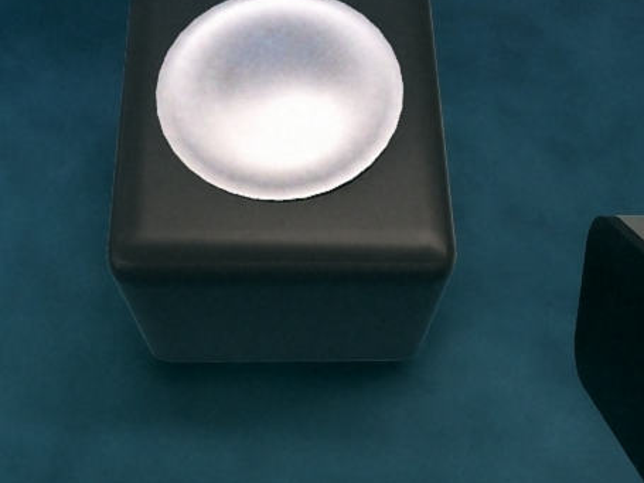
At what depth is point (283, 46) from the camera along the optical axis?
0.152 m

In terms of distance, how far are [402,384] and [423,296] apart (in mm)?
44

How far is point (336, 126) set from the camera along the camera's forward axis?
147mm

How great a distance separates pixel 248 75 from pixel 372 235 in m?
0.036

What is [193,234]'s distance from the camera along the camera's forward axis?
0.139 meters

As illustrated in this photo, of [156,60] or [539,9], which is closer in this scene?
[156,60]

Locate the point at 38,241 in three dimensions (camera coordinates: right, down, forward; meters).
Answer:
(-0.064, 0.000, 0.197)

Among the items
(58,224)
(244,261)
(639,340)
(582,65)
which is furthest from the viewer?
(582,65)

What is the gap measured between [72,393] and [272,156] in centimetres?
7.5

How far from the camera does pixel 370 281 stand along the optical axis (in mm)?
141

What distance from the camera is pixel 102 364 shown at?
18.6 centimetres

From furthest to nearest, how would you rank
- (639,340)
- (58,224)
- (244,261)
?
(58,224)
(244,261)
(639,340)

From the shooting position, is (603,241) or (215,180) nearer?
(603,241)

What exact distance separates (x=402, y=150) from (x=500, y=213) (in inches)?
2.59

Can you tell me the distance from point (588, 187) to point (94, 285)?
116mm

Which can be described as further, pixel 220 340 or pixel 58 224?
pixel 58 224

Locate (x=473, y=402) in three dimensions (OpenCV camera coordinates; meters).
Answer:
(0.032, 0.034, 0.186)

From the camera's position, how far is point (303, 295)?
0.146 meters

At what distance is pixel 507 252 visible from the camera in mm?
201

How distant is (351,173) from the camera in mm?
143

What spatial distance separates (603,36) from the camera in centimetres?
22.8

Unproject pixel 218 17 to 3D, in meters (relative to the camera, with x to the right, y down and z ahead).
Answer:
(-0.018, -0.040, 0.155)
